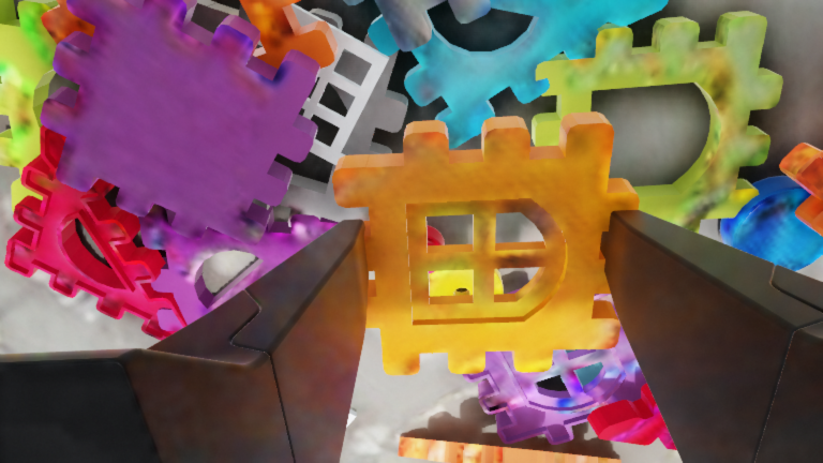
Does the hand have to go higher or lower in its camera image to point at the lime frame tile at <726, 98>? up
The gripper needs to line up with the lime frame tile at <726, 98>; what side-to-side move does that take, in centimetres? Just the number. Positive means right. +5.8
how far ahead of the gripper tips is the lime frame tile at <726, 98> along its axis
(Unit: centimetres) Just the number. 3.2
